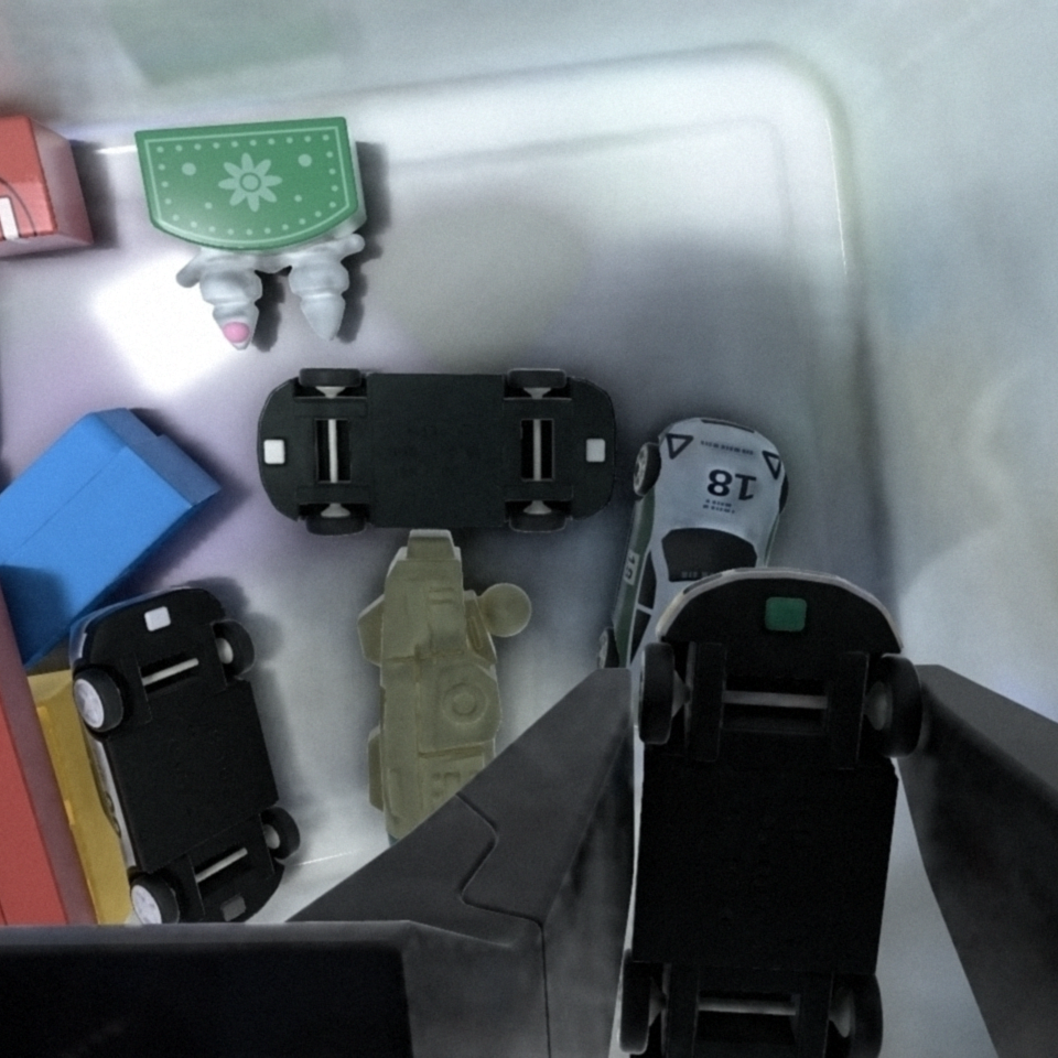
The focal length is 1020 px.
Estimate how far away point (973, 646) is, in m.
0.18
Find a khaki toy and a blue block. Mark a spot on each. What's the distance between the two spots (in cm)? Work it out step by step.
Khaki toy: pixel (420, 710), depth ≈ 17.7 cm
Blue block: pixel (61, 542), depth ≈ 15.9 cm
Difference across the image ≈ 6.0 cm
Depth difference = 17.7 − 15.9 = 1.8 cm
Total distance = √(difference across the image² + depth difference²) = √(6.0² + 1.8²) = 6.3 cm
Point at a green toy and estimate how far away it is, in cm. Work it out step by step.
Location: (269, 209)
Opposite edges: (184, 241), (364, 222)
Size in the image = √((364 − 184)² + (241 − 222)²) = 181 px
True size ≈ 3.0 cm
Depth = focal length × true size ÷ size in the image = 1020 × 3.0 ÷ 181 = 16.9 cm
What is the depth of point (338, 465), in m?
0.18
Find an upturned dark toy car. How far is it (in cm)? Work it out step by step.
Location: (765, 827)
Opposite edges: (640, 808), (893, 825)
Size in the image = √((893 − 640)² + (825 − 808)²) = 254 px
True size ≈ 2.6 cm
Depth = focal length × true size ÷ size in the image = 1020 × 2.6 ÷ 254 = 10.4 cm
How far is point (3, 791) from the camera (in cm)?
14.6
